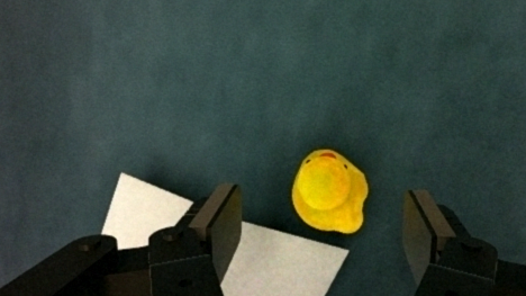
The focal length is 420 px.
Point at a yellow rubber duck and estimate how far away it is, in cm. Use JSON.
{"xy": [319, 199], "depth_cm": 17.6}
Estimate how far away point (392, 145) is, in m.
0.21
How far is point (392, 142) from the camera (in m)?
0.21
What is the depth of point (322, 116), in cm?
20.7
